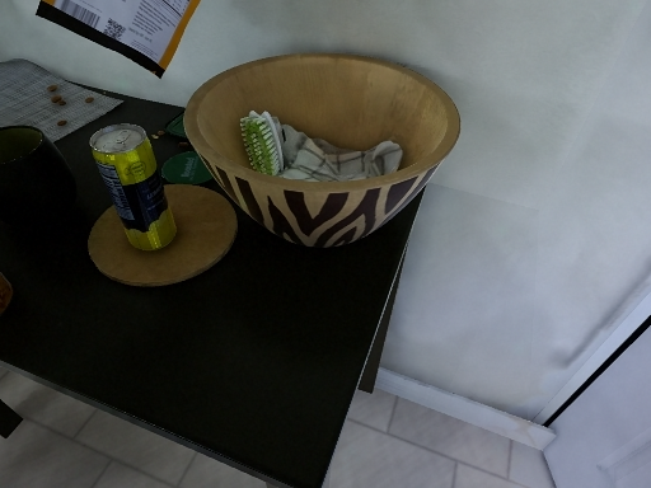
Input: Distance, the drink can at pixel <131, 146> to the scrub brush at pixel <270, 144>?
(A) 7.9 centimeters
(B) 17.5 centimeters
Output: (B) 17.5 centimeters
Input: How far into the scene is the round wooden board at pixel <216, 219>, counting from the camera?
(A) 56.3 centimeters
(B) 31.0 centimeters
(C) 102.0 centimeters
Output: (A) 56.3 centimeters
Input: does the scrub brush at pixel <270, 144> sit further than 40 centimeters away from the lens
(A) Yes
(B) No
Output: (A) Yes
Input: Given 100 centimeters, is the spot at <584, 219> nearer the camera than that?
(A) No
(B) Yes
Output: (B) Yes
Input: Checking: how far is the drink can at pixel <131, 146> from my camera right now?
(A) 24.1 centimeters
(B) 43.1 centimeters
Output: (B) 43.1 centimeters
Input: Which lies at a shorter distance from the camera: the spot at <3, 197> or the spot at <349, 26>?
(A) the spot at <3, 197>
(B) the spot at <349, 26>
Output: (A) the spot at <3, 197>
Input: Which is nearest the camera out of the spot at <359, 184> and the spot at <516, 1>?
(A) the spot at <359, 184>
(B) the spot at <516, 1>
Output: (A) the spot at <359, 184>
